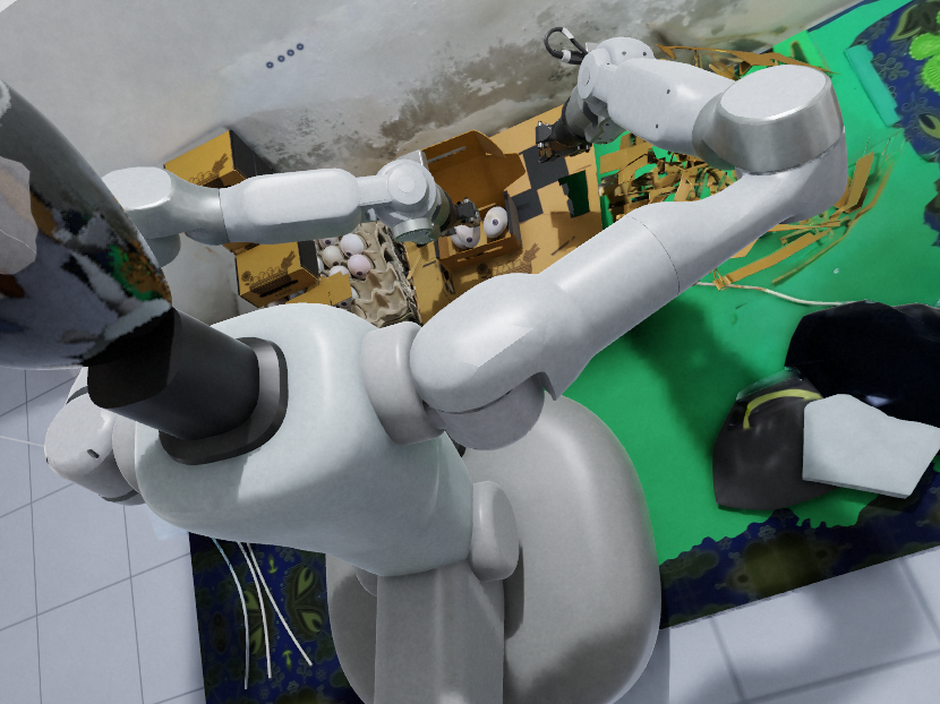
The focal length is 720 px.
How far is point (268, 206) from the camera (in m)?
0.95
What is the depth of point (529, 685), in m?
1.05
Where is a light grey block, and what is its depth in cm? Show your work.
Location: (849, 429)
Edge pixels: (864, 491), (879, 409)
Span in the image = √((879 - 864)² + (491 - 409)²) = 83 px
Real span ≈ 13.1 cm
Distance = focal length · real span / span in the image = 720 · 13.1 / 83 = 113.6 cm
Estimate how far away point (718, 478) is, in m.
1.25
